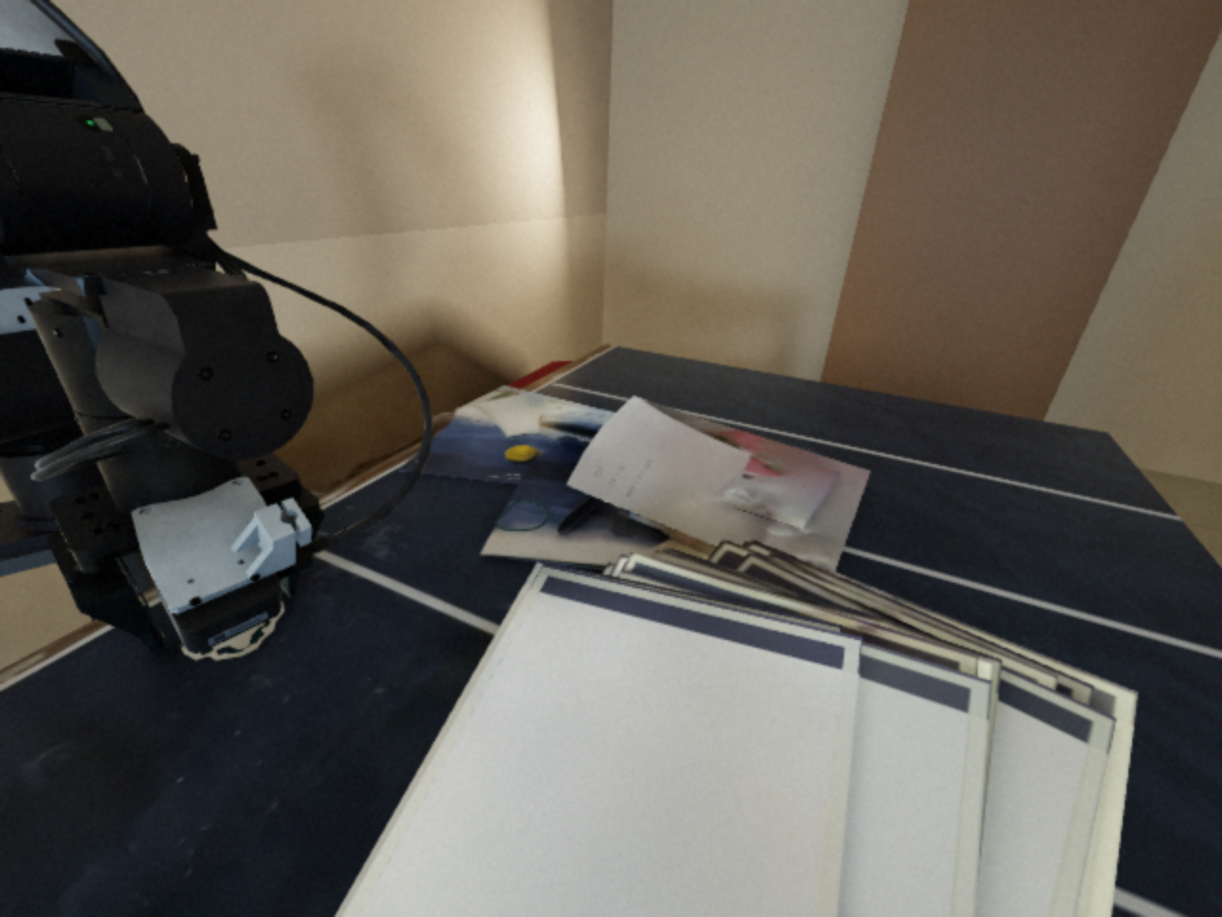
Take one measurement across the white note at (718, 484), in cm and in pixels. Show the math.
Actual size: about 22.8 cm
Endpoints: (590, 444), (851, 527)
Apparent size = sqrt((851 - 590)^2 + (527 - 444)^2) = 274 px
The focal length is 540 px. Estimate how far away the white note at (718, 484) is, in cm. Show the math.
Distance = focal length * actual size / apparent size = 540 * 22.8 / 274 = 44.9 cm
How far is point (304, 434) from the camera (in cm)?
140.3
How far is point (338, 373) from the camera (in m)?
1.45
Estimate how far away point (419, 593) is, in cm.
38.4
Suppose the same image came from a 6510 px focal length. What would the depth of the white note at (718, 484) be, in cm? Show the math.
Distance = focal length * actual size / apparent size = 6510 * 22.8 / 274 = 541.7 cm
